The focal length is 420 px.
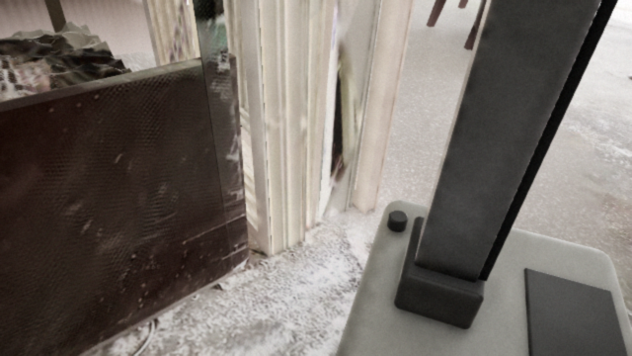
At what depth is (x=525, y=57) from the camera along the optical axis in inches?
17.85

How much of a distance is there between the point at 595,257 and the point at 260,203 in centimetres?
70.1

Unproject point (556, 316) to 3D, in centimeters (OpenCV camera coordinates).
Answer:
(40.7, 23.5, 71.4)

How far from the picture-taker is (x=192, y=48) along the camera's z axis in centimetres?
128.1

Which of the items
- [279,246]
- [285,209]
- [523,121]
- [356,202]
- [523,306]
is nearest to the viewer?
[523,121]

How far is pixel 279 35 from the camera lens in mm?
730

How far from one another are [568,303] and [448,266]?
0.847 feet

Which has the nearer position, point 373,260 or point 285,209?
point 373,260

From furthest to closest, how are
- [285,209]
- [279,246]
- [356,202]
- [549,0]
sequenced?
1. [356,202]
2. [279,246]
3. [285,209]
4. [549,0]

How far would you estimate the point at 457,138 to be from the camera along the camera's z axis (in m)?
0.533

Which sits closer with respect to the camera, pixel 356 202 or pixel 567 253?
pixel 567 253

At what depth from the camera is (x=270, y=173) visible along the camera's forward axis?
0.895 metres

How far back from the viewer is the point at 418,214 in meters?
0.911

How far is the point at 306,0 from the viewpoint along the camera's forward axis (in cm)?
72.1

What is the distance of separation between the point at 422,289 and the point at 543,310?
0.769 feet

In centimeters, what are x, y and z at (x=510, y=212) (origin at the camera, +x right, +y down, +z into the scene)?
(26.6, 4.7, 57.9)

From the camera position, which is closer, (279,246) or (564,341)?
(564,341)

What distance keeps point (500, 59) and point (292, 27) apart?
1.279 ft

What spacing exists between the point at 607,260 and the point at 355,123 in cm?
59.3

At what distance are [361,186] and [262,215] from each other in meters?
0.313

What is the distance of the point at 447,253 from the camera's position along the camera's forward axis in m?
0.647

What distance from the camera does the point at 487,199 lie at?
0.569 m

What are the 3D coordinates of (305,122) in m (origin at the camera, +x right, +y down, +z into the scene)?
(-0.021, -0.115, 0.872)
